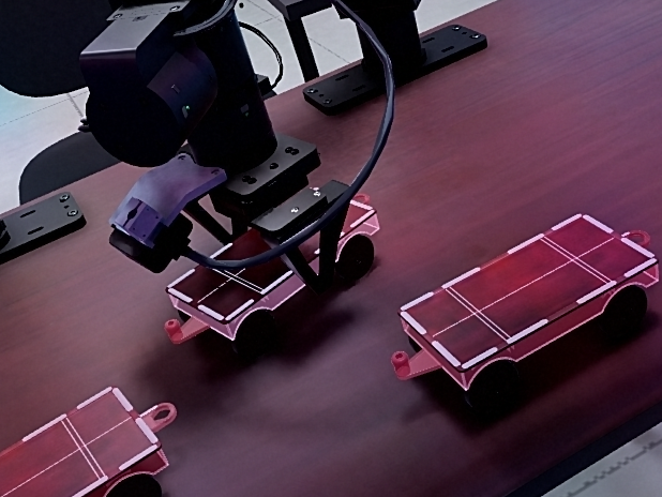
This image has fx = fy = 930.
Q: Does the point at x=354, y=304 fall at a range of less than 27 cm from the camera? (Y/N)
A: N
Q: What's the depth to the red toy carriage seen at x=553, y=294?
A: The depth is 56.8 cm.
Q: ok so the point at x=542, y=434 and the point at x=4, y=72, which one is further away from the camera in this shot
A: The point at x=4, y=72 sits farther back.
